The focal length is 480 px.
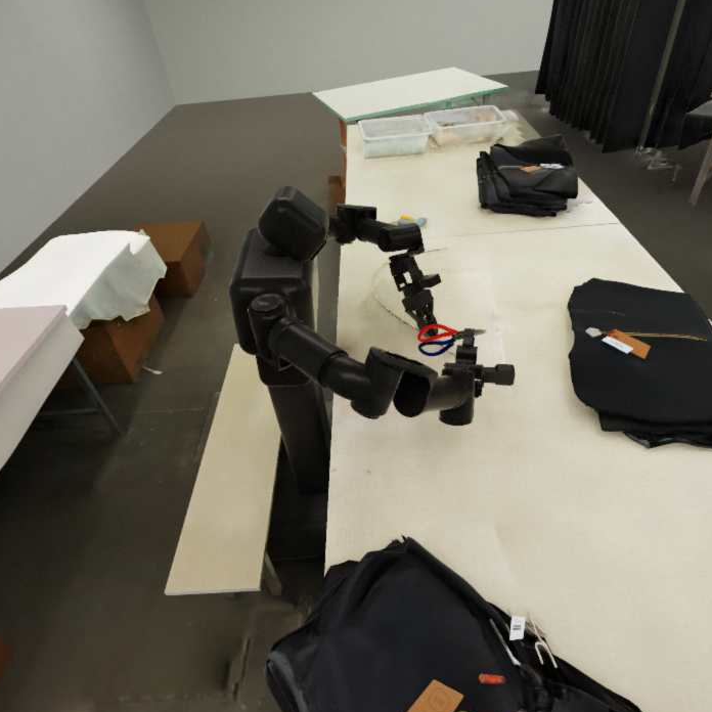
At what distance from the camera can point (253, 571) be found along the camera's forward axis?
139.6 centimetres

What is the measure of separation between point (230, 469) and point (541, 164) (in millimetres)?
1949

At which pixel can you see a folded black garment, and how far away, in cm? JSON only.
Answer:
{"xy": [371, 658], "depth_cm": 82.0}

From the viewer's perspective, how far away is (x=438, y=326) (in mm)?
1355

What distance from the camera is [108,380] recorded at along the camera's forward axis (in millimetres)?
2690

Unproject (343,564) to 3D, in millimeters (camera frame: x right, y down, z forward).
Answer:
(-27, 430, 1005)

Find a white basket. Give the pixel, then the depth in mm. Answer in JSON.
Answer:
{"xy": [382, 148], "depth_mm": 2804}

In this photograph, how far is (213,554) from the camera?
144.4 centimetres

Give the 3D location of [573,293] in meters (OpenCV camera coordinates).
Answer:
(0.737, -0.214, 1.628)

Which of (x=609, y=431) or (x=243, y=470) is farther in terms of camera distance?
(x=243, y=470)

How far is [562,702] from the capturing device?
2.489ft

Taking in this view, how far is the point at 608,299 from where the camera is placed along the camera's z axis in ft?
5.15

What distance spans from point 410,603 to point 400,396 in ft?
1.24

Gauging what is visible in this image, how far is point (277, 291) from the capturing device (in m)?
1.11

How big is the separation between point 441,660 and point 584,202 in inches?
80.50

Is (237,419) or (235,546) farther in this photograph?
(237,419)

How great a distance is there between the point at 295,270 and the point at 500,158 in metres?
1.68

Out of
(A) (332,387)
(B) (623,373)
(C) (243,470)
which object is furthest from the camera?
(C) (243,470)

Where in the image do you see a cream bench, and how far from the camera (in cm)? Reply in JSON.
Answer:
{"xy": [233, 492], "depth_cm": 159.8}

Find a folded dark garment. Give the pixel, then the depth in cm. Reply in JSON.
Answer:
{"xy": [669, 334], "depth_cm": 139.7}

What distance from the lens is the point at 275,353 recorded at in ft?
3.41
